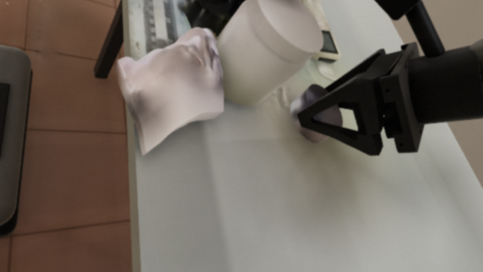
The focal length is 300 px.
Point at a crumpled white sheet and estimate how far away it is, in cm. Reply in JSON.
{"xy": [179, 100], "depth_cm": 21.2}
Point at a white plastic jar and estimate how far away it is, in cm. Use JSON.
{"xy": [257, 70], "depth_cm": 23.5}
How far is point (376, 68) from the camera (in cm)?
25.1
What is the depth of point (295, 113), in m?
0.308
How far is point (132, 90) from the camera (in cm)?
20.3
